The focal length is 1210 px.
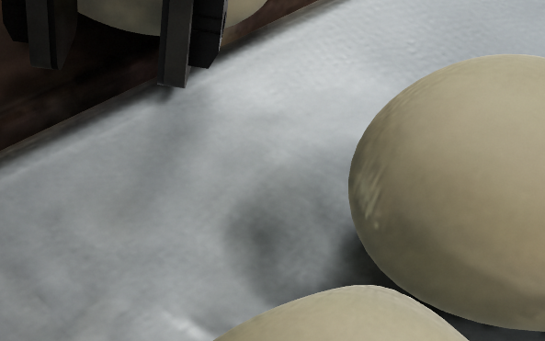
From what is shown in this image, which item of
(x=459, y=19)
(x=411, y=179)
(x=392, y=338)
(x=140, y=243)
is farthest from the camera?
(x=459, y=19)

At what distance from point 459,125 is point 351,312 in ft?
0.19

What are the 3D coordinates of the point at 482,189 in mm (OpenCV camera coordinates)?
(40, 4, 229)

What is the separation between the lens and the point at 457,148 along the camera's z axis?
234 millimetres

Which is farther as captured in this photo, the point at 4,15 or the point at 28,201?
the point at 4,15

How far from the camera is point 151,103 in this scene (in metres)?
0.29

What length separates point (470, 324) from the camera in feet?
0.83

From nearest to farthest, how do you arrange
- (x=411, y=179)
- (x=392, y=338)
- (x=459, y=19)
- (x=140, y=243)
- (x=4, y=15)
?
(x=392, y=338) → (x=411, y=179) → (x=140, y=243) → (x=4, y=15) → (x=459, y=19)

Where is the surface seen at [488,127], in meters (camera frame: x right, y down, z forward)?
(0.042, -0.008, 0.235)

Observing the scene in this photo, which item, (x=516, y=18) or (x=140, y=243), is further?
(x=516, y=18)

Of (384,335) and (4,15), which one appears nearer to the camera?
(384,335)

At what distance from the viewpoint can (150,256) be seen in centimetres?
25.7

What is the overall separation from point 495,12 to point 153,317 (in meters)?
0.15

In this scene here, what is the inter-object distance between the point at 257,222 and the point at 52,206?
45 mm

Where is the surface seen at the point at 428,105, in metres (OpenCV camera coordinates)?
(0.031, -0.013, 0.243)

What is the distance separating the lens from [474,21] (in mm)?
337

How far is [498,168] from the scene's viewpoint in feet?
0.76

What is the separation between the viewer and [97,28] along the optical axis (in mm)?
322

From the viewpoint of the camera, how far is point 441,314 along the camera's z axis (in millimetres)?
254

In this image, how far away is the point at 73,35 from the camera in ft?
0.99

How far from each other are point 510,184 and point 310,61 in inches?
3.84
